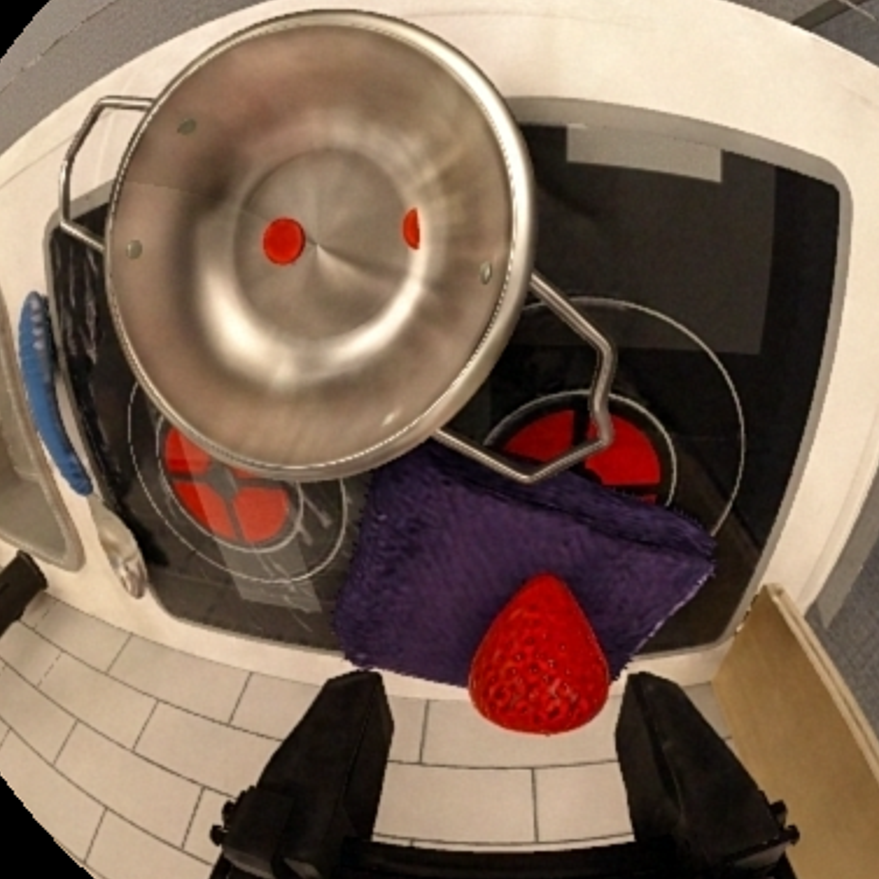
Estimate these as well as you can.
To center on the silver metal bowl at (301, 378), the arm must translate left.
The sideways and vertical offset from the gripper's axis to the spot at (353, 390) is four centimetres left and seven centimetres up.
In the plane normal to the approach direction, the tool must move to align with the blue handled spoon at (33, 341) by eighteen centimetres left and nine centimetres up.
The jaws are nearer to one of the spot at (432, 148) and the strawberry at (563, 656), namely the strawberry at (563, 656).
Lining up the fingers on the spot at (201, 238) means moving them eight centimetres left and eleven centimetres up.
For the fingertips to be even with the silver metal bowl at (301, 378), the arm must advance three centimetres.
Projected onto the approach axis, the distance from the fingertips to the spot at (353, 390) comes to three centimetres.
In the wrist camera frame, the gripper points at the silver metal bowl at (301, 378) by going up.
